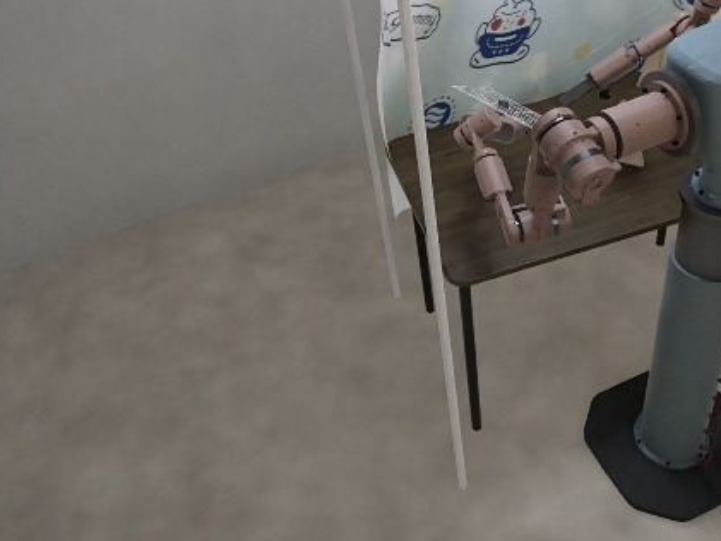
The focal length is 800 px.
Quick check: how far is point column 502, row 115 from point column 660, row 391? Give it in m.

0.8 m

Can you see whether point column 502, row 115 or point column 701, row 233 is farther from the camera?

point column 502, row 115

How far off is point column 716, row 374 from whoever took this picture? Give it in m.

2.0 m

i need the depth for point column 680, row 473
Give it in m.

2.3 m

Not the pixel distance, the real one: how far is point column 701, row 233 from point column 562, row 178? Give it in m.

0.5 m

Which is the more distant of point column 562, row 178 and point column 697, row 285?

point column 697, row 285

